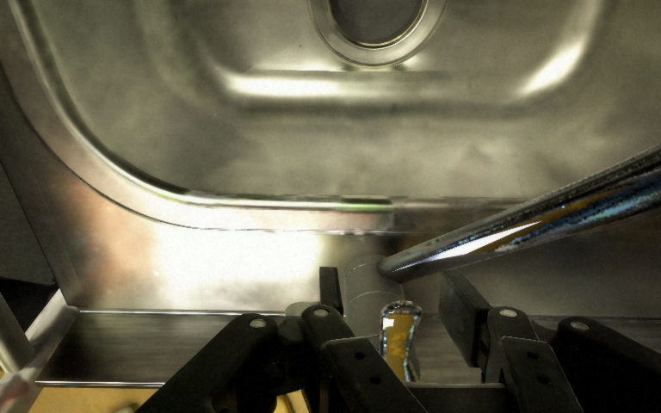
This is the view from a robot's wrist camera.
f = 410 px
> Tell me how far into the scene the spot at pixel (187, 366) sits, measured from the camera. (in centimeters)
Around 9.4 cm.
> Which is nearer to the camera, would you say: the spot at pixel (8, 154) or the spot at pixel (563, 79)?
The spot at pixel (8, 154).
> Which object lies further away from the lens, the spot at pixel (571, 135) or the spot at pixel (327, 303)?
The spot at pixel (571, 135).
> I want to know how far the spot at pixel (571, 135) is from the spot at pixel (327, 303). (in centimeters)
Around 30.0 cm.
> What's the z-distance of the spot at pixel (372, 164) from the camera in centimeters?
Around 32.0 cm.
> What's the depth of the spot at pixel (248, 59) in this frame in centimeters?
Around 37.2 cm.
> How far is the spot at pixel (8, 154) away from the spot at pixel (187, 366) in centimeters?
Around 25.3 cm.
